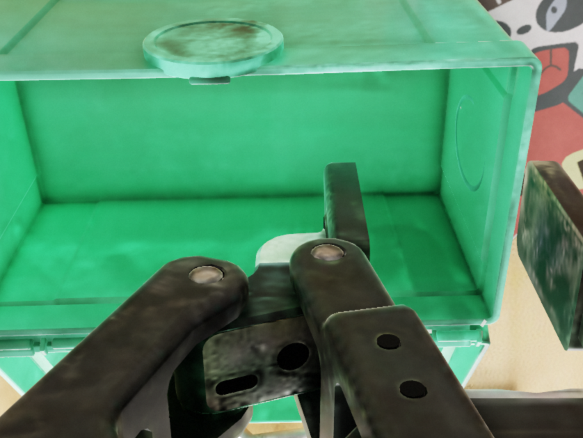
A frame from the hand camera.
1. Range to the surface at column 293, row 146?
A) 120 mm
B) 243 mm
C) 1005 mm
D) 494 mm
B
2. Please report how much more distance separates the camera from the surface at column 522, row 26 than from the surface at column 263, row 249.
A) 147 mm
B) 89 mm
B
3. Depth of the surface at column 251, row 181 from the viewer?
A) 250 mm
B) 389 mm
A
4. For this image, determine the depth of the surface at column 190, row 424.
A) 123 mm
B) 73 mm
A
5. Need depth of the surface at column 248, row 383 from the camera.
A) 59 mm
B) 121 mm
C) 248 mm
B
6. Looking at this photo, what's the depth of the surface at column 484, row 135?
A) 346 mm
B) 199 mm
B
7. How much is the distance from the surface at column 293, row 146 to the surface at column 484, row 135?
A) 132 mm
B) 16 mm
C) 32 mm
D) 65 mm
D
